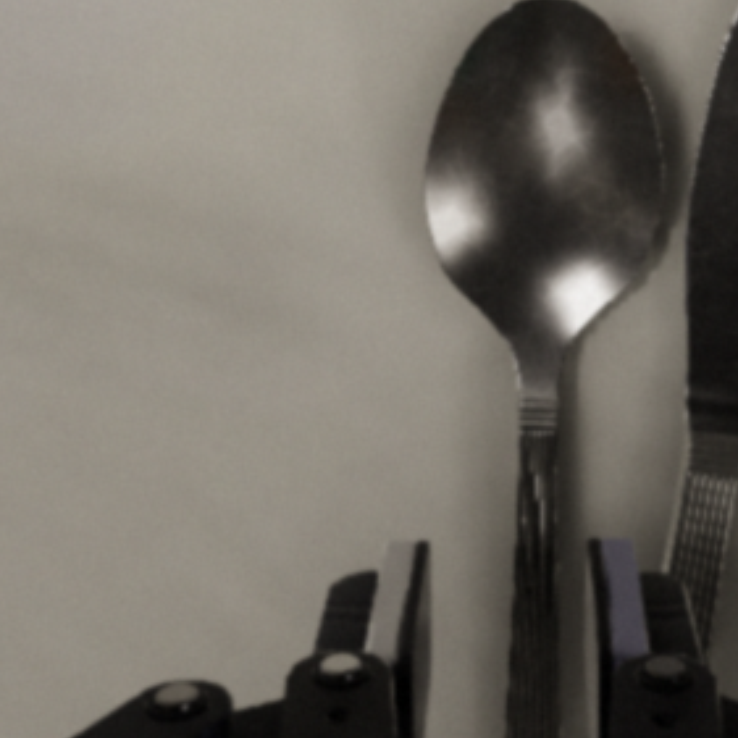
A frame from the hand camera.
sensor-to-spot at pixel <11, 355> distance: 25.9 cm
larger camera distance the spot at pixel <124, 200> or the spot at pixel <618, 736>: the spot at pixel <124, 200>
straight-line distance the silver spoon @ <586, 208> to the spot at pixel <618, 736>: 10.7 cm
